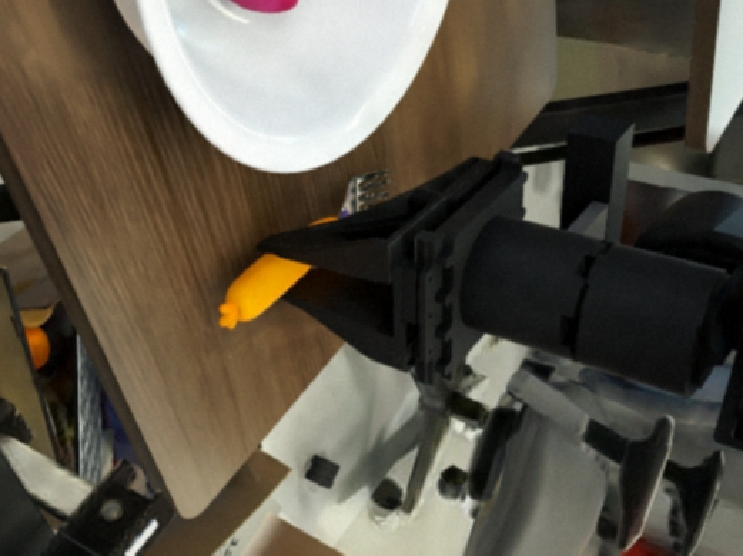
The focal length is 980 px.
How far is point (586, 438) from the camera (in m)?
1.67
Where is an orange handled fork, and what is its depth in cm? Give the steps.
Location: (285, 274)
Endpoints: (245, 272), (272, 303)
Apparent size = sqrt((272 - 245)^2 + (303 - 272)^2) = 41 px
Actual size ≈ 2.0 cm
Distance = focal length * actual size / apparent size = 980 * 2.0 / 41 = 47.8 cm
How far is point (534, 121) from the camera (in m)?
0.75
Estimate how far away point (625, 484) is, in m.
1.61
